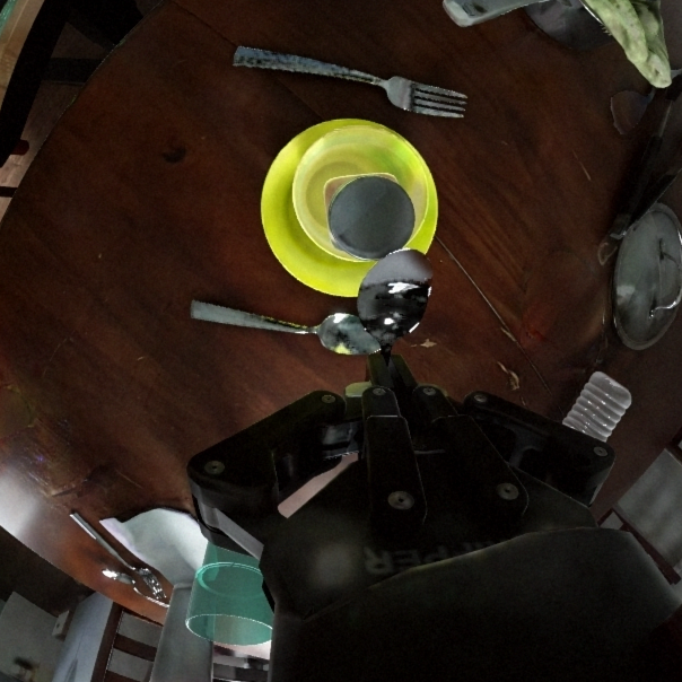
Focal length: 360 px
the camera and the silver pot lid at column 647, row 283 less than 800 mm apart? Yes
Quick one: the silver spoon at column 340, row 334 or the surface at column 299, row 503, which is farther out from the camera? The surface at column 299, row 503
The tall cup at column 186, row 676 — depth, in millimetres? 269 mm
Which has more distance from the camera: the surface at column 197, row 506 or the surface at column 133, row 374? The surface at column 133, row 374
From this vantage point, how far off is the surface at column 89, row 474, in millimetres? 326 mm
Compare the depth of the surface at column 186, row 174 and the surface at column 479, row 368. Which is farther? The surface at column 479, row 368
